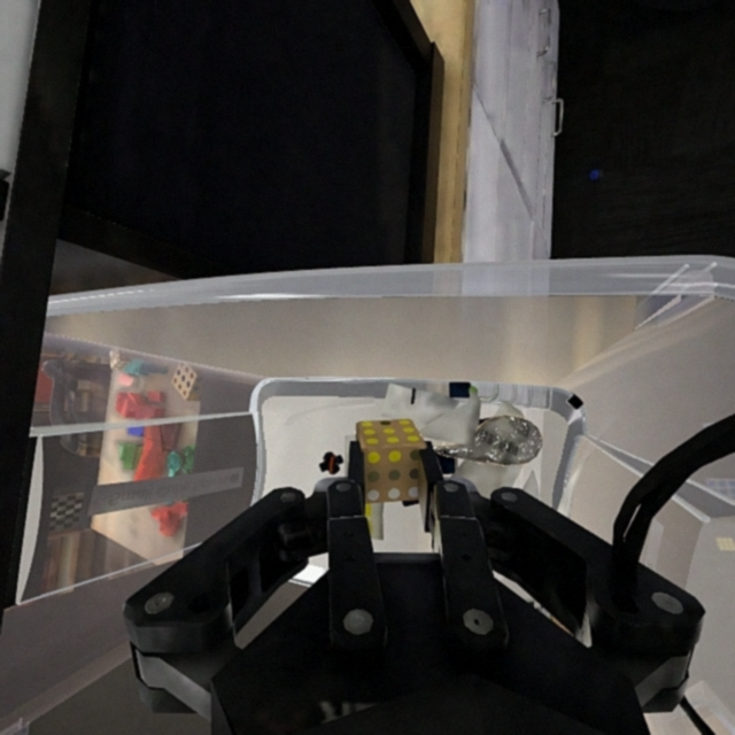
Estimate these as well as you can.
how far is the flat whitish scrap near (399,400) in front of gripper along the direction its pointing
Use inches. Approx. 9.2 in
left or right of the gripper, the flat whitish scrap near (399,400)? Right
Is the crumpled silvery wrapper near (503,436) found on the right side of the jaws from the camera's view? Yes
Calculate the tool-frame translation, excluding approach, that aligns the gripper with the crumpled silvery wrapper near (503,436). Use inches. 4.6 in right and 2.7 in down
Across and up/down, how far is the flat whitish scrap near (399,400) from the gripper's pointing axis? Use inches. 0.9 in right and 2.1 in down
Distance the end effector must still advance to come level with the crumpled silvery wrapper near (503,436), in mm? Approx. 172 mm
